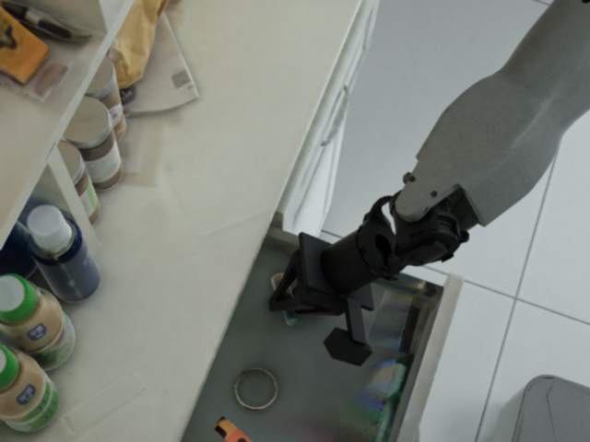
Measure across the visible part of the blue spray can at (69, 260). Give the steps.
Real size ~ 5.2 cm
Opposite edges: (42, 274), (90, 250)
Size in pixels = sqrt((90 - 42)**2 + (274 - 250)**2) = 54 px
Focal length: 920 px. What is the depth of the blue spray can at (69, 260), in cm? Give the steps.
Distance = focal length * real size / size in pixels = 920 * 5.2 / 54 = 88.6 cm
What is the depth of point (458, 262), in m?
2.06
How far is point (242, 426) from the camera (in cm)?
101.5
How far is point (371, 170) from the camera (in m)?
2.14
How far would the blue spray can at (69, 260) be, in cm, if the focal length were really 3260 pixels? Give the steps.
Distance = focal length * real size / size in pixels = 3260 * 5.2 / 54 = 313.9 cm
